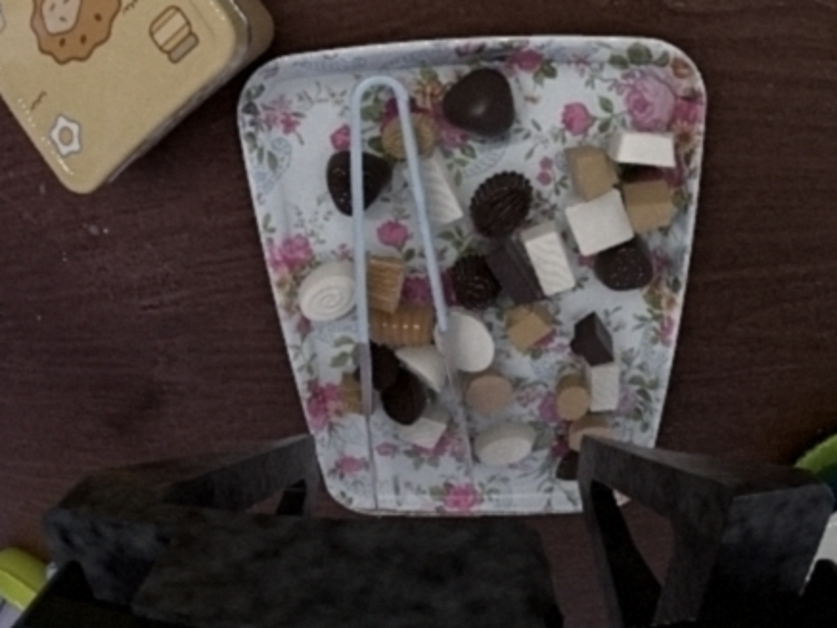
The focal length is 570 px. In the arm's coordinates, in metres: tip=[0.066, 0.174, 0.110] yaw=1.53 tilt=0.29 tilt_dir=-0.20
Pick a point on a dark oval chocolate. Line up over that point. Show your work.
Dark oval chocolate: at (512, 203)
Spot straight below the gripper: (462, 226)
Error right in the image ≈ 0.022 m
Error up in the image ≈ 0.020 m
Image right, in the arm's axes = (cos(yaw), sin(yaw)) = (cos(1.53), sin(1.53)) = (0.041, 0.999)
Image up, in the arm's axes = (-sin(yaw), cos(yaw)) = (-0.999, 0.041)
Move = error right * image right + error up * image up = 0.022 * (0.041, 0.999) + 0.020 * (-0.999, 0.041) = (-0.019, 0.023) m
Goal = tip + move = (0.066, 0.174) + (-0.019, 0.023) = (0.047, 0.197) m
Length of the move = sqrt((-0.019)^2 + 0.023^2) = 0.030 m
Lined up to begin with (within 0.02 m)? 0.030 >= 0.02, so no
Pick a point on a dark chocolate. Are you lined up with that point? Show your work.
Dark chocolate: at (636, 263)
Spot straight below the gripper: (462, 226)
Error right in the image ≈ 0.085 m
Error up in the image ≈ -0.009 m
Image right, in the arm's axes = (cos(yaw), sin(yaw)) = (cos(1.53), sin(1.53)) = (0.041, 0.999)
Image up, in the arm's axes = (-sin(yaw), cos(yaw)) = (-0.999, 0.041)
Move = error right * image right + error up * image up = 0.085 * (0.041, 0.999) + (-0.009) * (-0.999, 0.041) = (0.012, 0.085) m
Goal = tip + move = (0.066, 0.174) + (0.012, 0.085) = (0.078, 0.259) m
Length of the move = sqrt(0.012^2 + 0.085^2) = 0.086 m
Lined up (within 0.02 m)? 0.086 >= 0.02, so no
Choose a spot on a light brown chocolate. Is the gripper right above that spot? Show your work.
Light brown chocolate: at (654, 211)
Spot straight below the gripper: (462, 226)
Error right in the image ≈ 0.088 m
Error up in the image ≈ 0.021 m
Image right, in the arm's axes = (cos(yaw), sin(yaw)) = (cos(1.53), sin(1.53)) = (0.041, 0.999)
Image up, in the arm's axes = (-sin(yaw), cos(yaw)) = (-0.999, 0.041)
Move = error right * image right + error up * image up = 0.088 * (0.041, 0.999) + 0.021 * (-0.999, 0.041) = (-0.017, 0.089) m
Goal = tip + move = (0.066, 0.174) + (-0.017, 0.089) = (0.049, 0.263) m
Length of the move = sqrt((-0.017)^2 + 0.089^2) = 0.091 m
Lined up (within 0.02 m)? 0.091 >= 0.02, so no
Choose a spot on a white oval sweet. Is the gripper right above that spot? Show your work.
White oval sweet: at (493, 450)
Spot straight below the gripper: (462, 226)
Error right in the image ≈ 0.022 m
Error up in the image ≈ -0.141 m
Image right, in the arm's axes = (cos(yaw), sin(yaw)) = (cos(1.53), sin(1.53)) = (0.041, 0.999)
Image up, in the arm's axes = (-sin(yaw), cos(yaw)) = (-0.999, 0.041)
Move = error right * image right + error up * image up = 0.022 * (0.041, 0.999) + (-0.141) * (-0.999, 0.041) = (0.142, 0.016) m
Goal = tip + move = (0.066, 0.174) + (0.142, 0.016) = (0.208, 0.190) m
Length of the move = sqrt(0.142^2 + 0.016^2) = 0.143 m
Lined up (within 0.02 m)? 0.143 >= 0.02, so no
